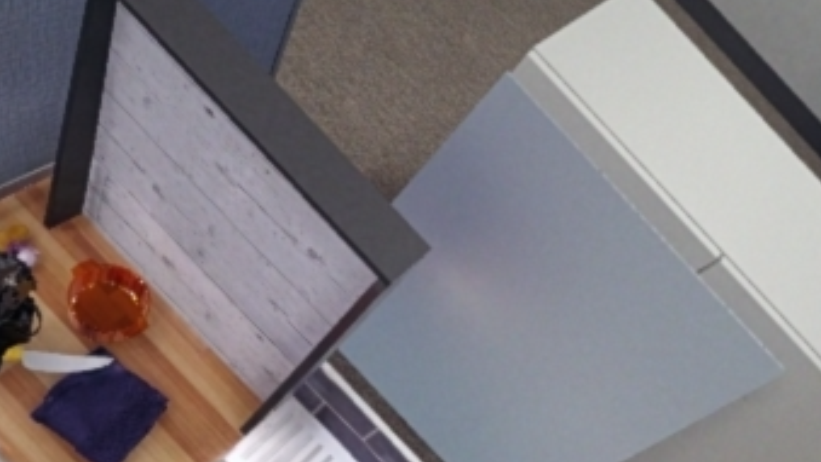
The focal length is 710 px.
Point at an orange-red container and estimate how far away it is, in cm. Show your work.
Position in the image: (95, 289)
Edges: (108, 263), (108, 343)
Size in pixels = 343 − 263 = 80 px
Actual size ≈ 9.4 cm
Distance from the camera = focal length × actual size / size in pixels = 710 × 9.4 / 80 = 83.4 cm
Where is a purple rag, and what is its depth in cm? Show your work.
Position in the image: (117, 397)
Edges: (60, 377), (140, 440)
Size in pixels = √((140 − 60)² + (440 − 377)²) = 102 px
Actual size ≈ 10.8 cm
Distance from the camera = focal length × actual size / size in pixels = 710 × 10.8 / 102 = 75.2 cm
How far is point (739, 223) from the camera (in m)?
1.201
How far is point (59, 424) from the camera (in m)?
0.741
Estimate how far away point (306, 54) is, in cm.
191.4
